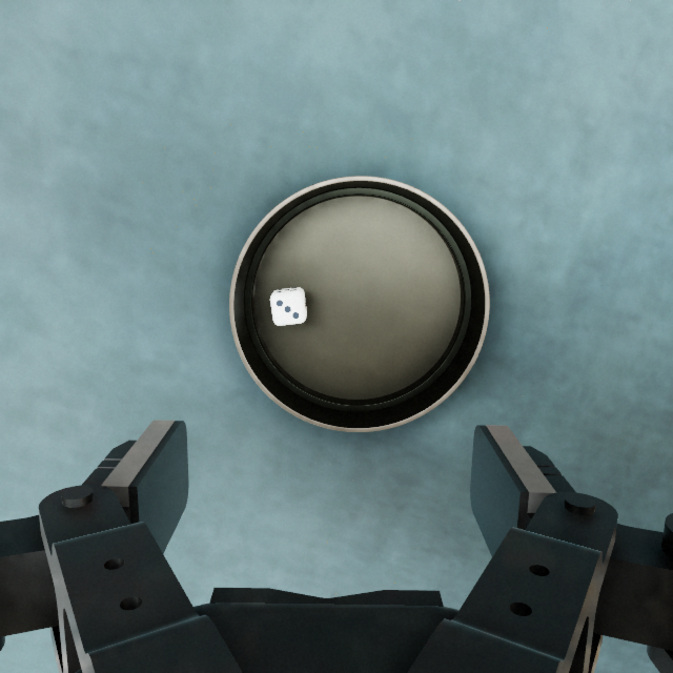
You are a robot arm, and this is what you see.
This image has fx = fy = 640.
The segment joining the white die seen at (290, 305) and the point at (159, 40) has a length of 4in.
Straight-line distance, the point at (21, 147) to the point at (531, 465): 7in.
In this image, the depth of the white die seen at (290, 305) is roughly 8in.
